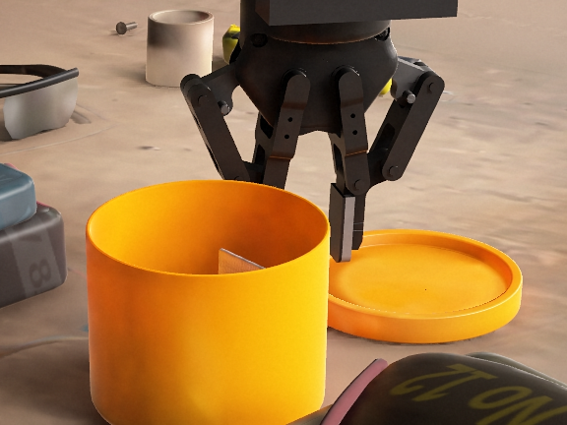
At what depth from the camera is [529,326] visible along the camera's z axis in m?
1.033

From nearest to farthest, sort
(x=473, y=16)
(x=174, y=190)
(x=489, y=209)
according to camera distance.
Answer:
1. (x=174, y=190)
2. (x=489, y=209)
3. (x=473, y=16)

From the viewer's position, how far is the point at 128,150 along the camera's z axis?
127.2 cm

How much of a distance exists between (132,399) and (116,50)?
61.6 centimetres

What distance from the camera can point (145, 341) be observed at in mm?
881

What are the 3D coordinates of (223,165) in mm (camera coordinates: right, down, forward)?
(-30, -23, 995)

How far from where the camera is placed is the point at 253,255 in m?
0.976

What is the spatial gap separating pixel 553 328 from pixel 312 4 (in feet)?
0.771

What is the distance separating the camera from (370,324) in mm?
1008

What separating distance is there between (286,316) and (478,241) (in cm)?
24.1

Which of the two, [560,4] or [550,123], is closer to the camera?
[550,123]

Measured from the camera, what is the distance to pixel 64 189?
1203 millimetres

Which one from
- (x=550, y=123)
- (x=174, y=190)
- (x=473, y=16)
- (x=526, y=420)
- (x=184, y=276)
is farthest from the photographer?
(x=473, y=16)

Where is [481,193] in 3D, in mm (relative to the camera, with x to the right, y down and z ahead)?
(120, -12, 1213)

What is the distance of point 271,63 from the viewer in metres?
0.983

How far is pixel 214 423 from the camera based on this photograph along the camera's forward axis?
2.917 feet

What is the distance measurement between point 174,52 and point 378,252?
0.340 m

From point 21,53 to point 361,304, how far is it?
0.516 m

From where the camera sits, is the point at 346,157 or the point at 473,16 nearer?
the point at 346,157

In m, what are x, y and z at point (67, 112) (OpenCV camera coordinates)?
(-0.141, -0.065, 1.307)

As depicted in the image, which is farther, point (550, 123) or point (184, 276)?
point (550, 123)

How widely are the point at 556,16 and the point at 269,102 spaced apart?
0.648 m

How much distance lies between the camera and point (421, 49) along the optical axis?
1.495 meters
